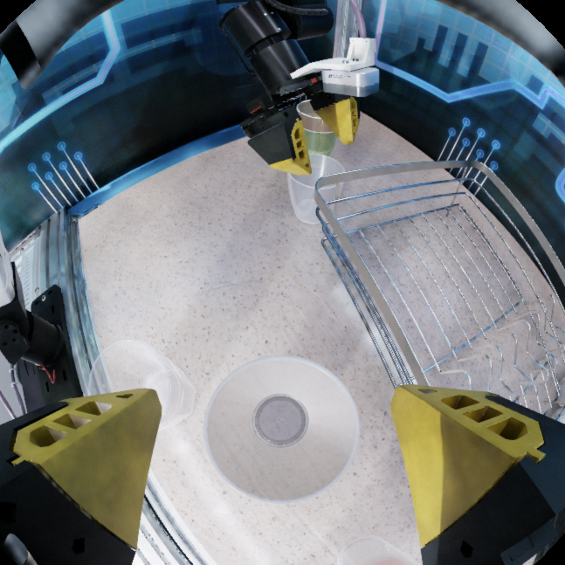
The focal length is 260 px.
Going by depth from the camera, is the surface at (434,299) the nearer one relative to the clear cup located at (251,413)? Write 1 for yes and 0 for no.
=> 0
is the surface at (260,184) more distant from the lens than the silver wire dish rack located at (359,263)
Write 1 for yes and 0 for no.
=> 1
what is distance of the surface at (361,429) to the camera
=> Approximately 0.236 m.
